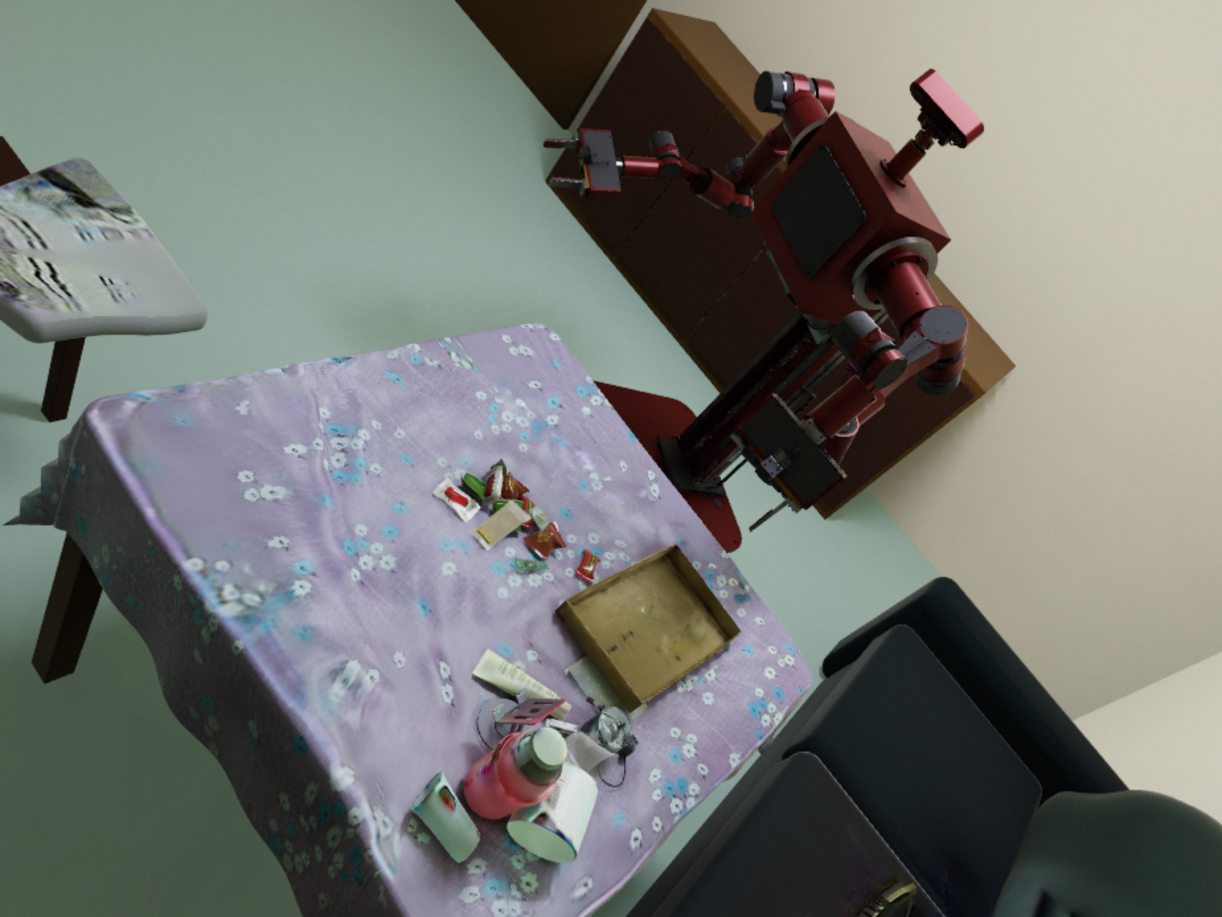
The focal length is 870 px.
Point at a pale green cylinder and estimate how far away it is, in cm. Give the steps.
Location: (454, 822)
Opposite edges: (424, 788), (474, 846)
Size in pixels = sqrt((474 - 424)^2 + (846 - 788)^2) = 77 px
True size: about 10.0 cm
Depth = focal length * true size / size in pixels = 870 * 10.0 / 77 = 113.0 cm
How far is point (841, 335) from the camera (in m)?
1.247
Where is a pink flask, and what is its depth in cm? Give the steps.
Location: (503, 766)
Opposite edges: (488, 753), (534, 804)
Size in pixels = sqrt((534 - 488)^2 + (804 - 753)^2) = 69 px
True size: about 8.7 cm
Depth = focal length * true size / size in pixels = 870 * 8.7 / 69 = 109.7 cm
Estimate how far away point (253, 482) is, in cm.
119.9
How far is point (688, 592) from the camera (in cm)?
160.4
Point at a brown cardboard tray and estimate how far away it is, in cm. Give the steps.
Location: (656, 627)
Opposite edges: (613, 574), (686, 673)
Size in pixels = sqrt((686 - 613)^2 + (673 - 574)^2) = 123 px
True size: about 20.9 cm
Depth = focal length * true size / size in pixels = 870 * 20.9 / 123 = 147.8 cm
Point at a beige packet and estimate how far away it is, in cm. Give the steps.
Location: (504, 518)
Opposite edges: (478, 540), (520, 509)
Size in pixels = sqrt((520 - 478)^2 + (540 - 509)^2) = 52 px
True size: about 8.8 cm
Depth = focal length * true size / size in pixels = 870 * 8.8 / 52 = 147.2 cm
